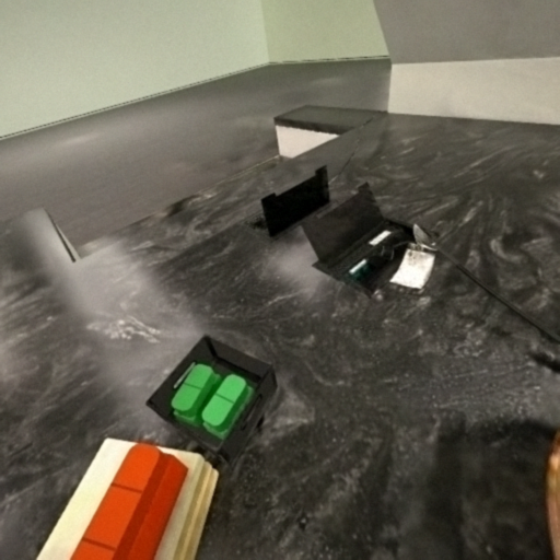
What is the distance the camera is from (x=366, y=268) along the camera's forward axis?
0.540 m

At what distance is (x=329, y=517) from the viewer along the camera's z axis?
0.277 m

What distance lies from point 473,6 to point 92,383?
4.107 ft

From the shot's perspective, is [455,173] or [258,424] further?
[455,173]

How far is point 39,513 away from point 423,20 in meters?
1.386

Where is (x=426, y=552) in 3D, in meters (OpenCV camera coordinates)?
(0.125, 0.233, 0.250)

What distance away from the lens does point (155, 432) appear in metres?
0.362

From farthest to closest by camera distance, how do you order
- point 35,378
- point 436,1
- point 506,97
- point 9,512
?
point 506,97
point 436,1
point 35,378
point 9,512

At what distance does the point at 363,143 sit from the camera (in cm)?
99.8

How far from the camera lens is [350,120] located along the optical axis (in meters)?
1.218

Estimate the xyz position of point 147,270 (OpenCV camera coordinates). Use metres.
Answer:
(-0.284, -0.020, 0.626)

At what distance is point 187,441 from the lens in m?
0.349

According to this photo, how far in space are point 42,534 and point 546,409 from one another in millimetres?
547

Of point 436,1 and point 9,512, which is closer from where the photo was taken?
point 9,512

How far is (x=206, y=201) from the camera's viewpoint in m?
0.839

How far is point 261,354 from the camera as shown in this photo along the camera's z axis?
0.424m

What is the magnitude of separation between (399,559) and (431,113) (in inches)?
51.54
